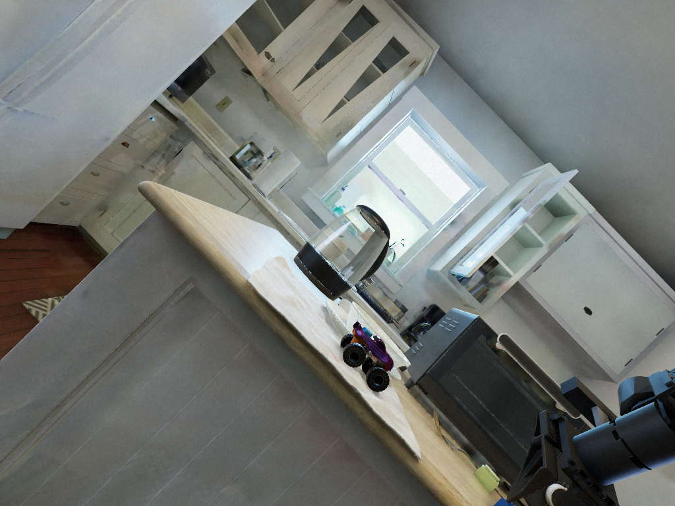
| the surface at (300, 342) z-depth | 0.400 metres |
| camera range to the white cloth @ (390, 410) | 0.425 metres |
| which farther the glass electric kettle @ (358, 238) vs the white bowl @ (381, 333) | The glass electric kettle |
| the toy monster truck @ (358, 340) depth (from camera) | 0.456 metres |
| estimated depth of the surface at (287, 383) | 0.436 metres |
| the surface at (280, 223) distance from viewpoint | 2.010 metres |
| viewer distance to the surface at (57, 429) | 0.436 metres |
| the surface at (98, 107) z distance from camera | 1.394 metres |
